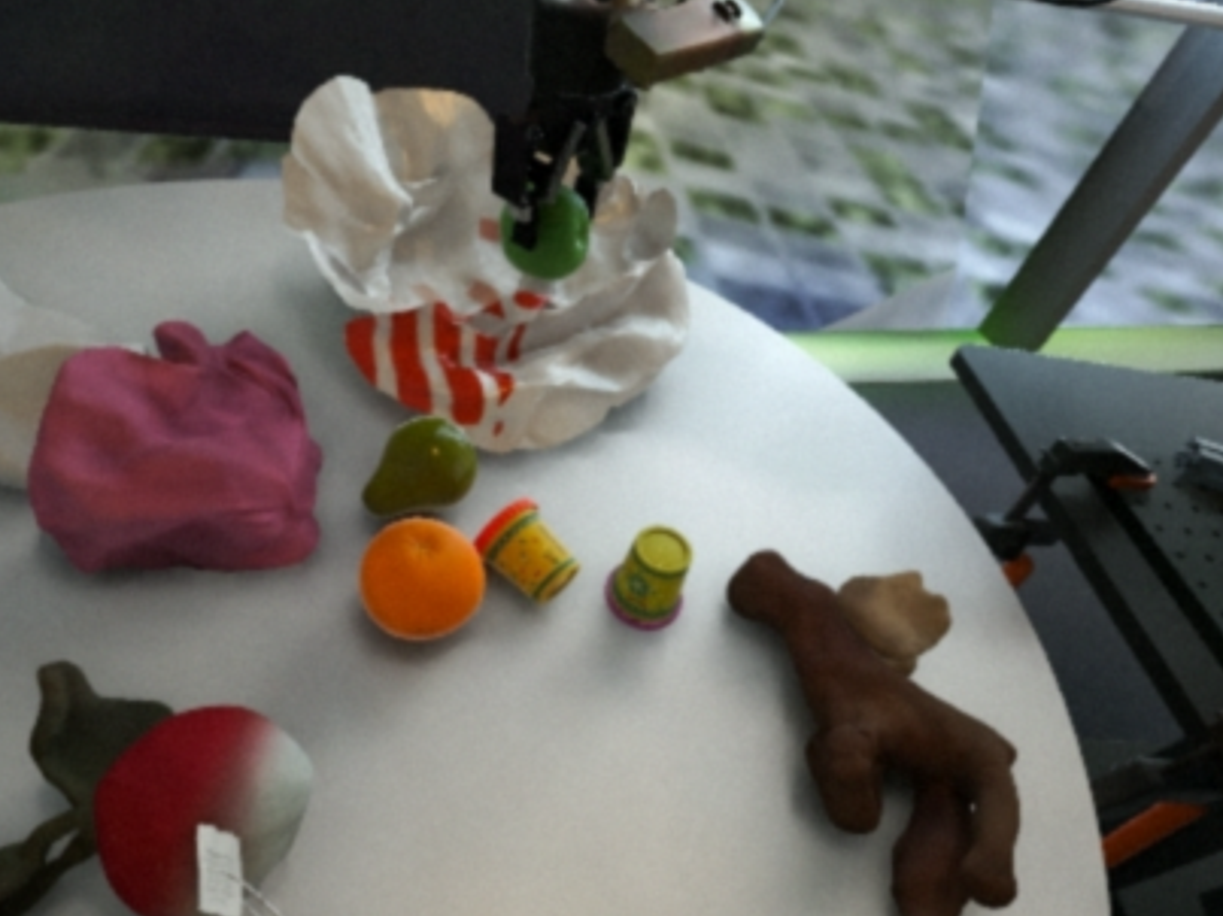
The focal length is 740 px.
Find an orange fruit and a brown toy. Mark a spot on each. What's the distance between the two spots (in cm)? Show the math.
Orange fruit: pixel (417, 568), depth ~ 40.6 cm
Brown toy: pixel (869, 711), depth ~ 40.1 cm
Difference across the image ~ 25.7 cm
Depth difference = 40.6 - 40.1 = 0.5 cm
Straight-line distance = sqrt(difference across the image**2 + depth difference**2) = sqrt(25.7**2 + 0.5**2) = 25.7 cm
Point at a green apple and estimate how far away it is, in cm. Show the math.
Position in the image: (562, 259)
Edges: (504, 251), (591, 223)
Size in pixels = sqrt((591 - 504)**2 + (251 - 223)**2) = 91 px
Real size ~ 7.9 cm
Distance from the camera = focal length * real size / size in pixels = 740 * 7.9 / 91 = 64.2 cm
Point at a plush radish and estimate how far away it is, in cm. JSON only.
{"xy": [144, 796], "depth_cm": 27.8}
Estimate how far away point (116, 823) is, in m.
0.277
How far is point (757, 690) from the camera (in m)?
0.467
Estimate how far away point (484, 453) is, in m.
0.569
